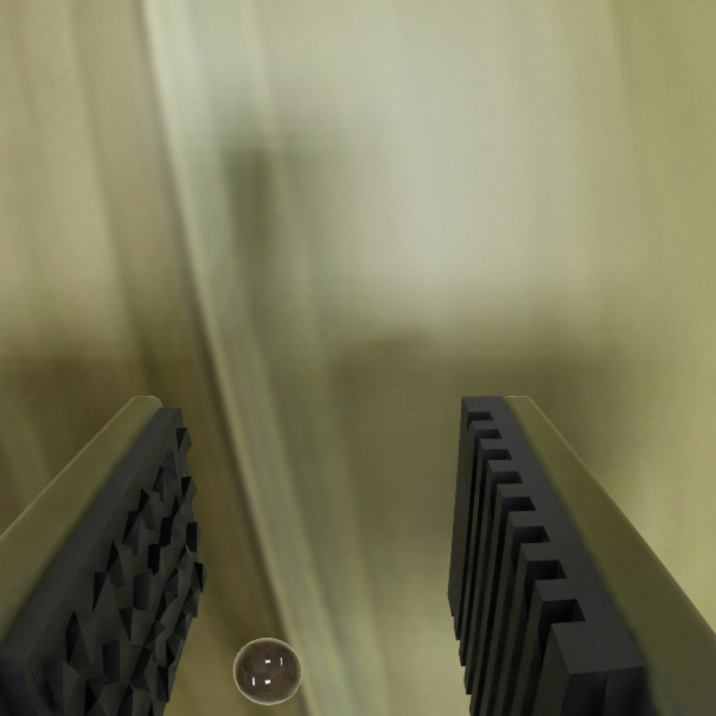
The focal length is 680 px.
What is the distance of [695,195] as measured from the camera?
120 millimetres

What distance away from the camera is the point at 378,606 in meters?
0.14

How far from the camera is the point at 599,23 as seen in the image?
0.365ft

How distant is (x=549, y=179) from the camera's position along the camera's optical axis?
11.8 cm

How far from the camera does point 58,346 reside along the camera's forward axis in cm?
12.0

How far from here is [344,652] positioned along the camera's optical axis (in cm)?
13.9

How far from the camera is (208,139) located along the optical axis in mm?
113

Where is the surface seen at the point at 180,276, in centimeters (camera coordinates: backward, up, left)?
(-11.8, 1.5, 3.2)

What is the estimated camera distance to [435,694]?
0.14 m

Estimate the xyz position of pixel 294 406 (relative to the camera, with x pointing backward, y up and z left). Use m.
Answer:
(-0.125, -0.009, 0.012)

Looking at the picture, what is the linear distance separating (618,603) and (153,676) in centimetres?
3.9

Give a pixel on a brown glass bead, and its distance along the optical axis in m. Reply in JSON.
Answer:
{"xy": [260, 660], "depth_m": 0.126}

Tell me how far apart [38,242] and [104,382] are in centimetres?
2.9

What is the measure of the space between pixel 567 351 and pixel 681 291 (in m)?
0.03
